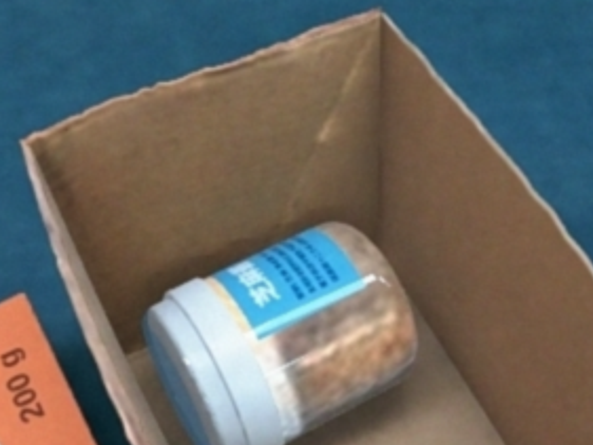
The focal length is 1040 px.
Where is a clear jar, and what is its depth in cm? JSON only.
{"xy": [336, 283], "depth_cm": 38.7}
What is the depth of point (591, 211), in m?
0.495
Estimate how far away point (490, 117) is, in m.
0.529
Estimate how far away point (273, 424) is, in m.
0.379
